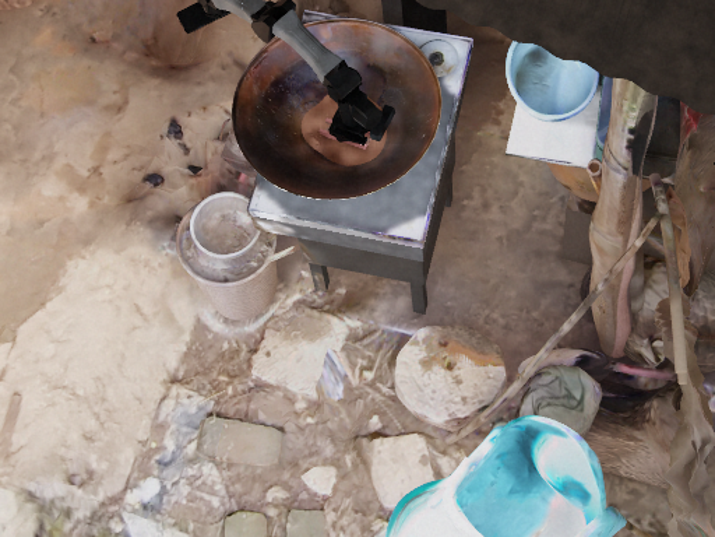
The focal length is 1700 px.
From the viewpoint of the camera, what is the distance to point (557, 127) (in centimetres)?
425.9

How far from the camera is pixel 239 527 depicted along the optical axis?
15.319 feet

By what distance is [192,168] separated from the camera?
4980mm

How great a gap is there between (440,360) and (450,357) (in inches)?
1.13

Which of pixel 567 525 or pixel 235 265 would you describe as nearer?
pixel 567 525

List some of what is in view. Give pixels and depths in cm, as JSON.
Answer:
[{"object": "round container", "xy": [229, 218], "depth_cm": 469.5}, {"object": "round stone", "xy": [460, 382], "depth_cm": 475.5}]

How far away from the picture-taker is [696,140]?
13.208 ft

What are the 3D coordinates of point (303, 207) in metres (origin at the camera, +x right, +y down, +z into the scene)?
(-0.134, -0.151, 4.240)

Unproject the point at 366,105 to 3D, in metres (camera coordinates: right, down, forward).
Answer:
(0.022, -0.392, 4.108)

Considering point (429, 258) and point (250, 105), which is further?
point (429, 258)

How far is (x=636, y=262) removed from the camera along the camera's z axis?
4.301 meters

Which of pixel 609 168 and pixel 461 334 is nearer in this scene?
pixel 609 168

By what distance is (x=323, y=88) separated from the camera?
14.420 feet

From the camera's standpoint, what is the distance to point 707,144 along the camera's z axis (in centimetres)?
409.1

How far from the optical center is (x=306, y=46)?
409.9 cm

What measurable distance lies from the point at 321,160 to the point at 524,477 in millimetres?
945

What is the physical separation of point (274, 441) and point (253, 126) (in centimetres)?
96.5

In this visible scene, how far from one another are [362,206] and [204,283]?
613mm
